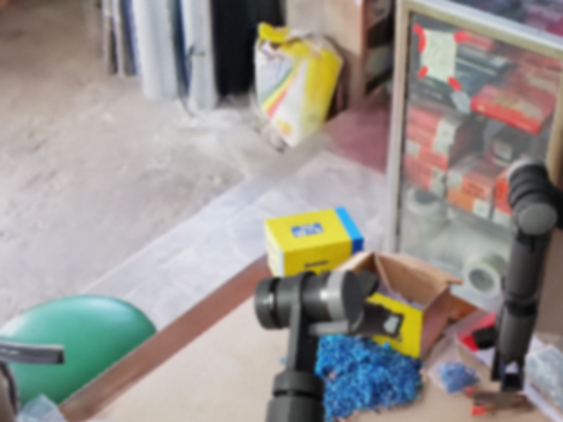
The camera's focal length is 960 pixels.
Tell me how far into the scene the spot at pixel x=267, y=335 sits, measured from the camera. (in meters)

1.58

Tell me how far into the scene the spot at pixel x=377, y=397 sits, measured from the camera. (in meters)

1.45

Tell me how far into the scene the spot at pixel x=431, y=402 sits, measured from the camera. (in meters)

1.45

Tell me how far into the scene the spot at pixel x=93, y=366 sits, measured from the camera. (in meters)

1.92

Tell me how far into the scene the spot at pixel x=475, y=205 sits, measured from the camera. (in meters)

2.05

